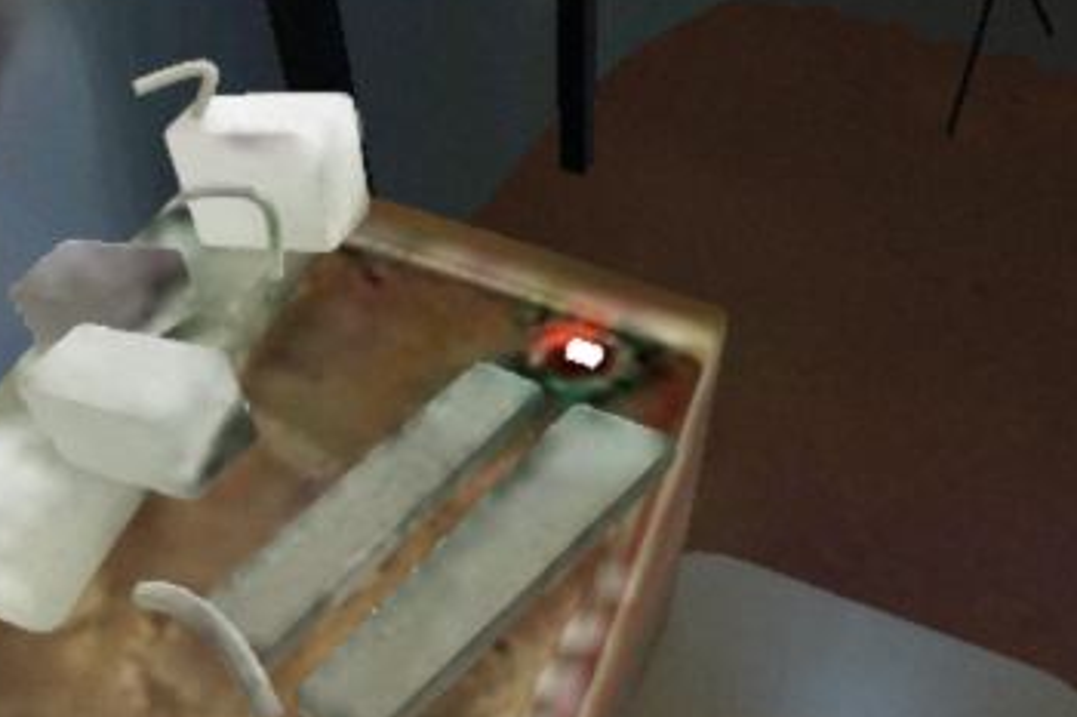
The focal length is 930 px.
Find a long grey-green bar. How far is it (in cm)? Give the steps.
Location: (413, 629)
Edges: (446, 535), (522, 612)
Apparent size = √((522 − 446)² + (612 − 535)²) = 108 px
Real size ≈ 3.8 cm
Distance from the camera = focal length × real size ÷ apparent size = 930 × 3.8 ÷ 108 = 32.7 cm
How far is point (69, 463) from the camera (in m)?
0.34
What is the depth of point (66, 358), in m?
0.30
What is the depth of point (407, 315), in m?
0.41
